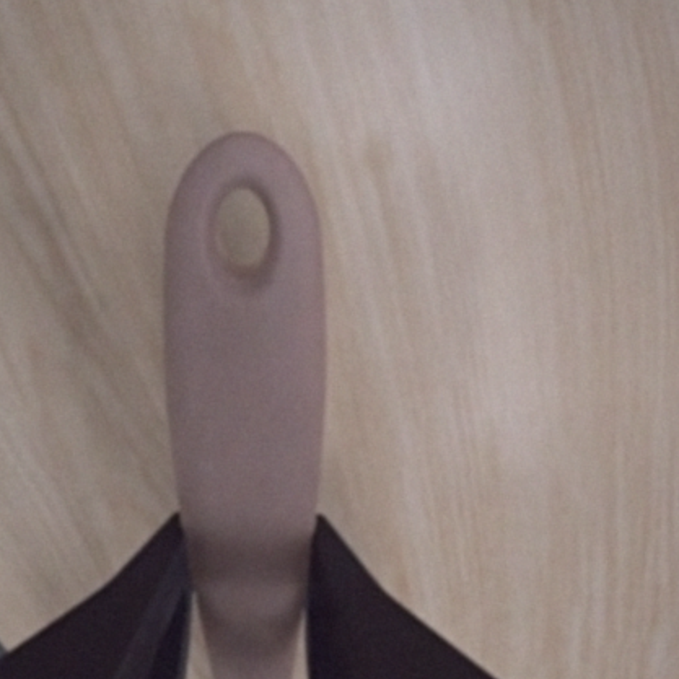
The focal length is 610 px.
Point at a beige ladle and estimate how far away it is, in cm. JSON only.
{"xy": [251, 391], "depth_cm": 8.4}
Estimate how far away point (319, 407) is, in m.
0.09
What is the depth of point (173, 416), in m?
0.09
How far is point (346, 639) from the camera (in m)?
0.07
